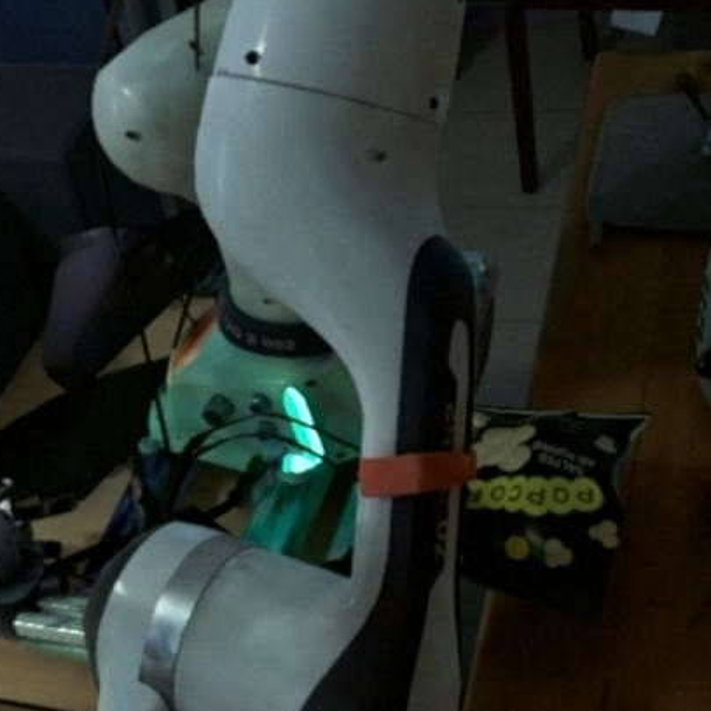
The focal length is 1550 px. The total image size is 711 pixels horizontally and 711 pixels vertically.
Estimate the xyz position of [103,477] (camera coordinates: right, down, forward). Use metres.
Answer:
(-0.225, 0.110, 1.373)

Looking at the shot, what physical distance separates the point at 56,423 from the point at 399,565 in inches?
31.67

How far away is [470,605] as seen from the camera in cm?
218.6

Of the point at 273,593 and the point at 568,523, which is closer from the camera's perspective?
the point at 273,593

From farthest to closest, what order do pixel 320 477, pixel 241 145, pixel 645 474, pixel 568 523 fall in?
pixel 320 477 > pixel 645 474 > pixel 568 523 > pixel 241 145

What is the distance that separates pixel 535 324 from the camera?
2.62 m

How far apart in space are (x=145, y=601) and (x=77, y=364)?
673mm

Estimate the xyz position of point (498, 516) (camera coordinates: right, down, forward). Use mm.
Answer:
(90, 101, 979)

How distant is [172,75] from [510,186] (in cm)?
195.0

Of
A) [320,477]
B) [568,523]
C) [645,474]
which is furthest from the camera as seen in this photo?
[320,477]

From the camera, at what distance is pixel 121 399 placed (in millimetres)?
1435

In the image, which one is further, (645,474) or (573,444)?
(645,474)

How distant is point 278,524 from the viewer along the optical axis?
1.25m

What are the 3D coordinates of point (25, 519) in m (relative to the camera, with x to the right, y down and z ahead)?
(-0.272, 0.135, 1.255)

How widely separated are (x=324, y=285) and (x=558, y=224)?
7.177 ft

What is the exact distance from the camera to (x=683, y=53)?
153.4cm

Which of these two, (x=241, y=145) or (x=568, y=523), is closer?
(x=241, y=145)

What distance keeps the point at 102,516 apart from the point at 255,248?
701 millimetres

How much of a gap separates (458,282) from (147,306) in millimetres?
656

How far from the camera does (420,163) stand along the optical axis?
699 millimetres

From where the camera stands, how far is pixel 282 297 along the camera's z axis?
700 millimetres

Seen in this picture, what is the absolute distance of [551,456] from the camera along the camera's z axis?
1004 millimetres

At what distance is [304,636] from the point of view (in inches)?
26.75
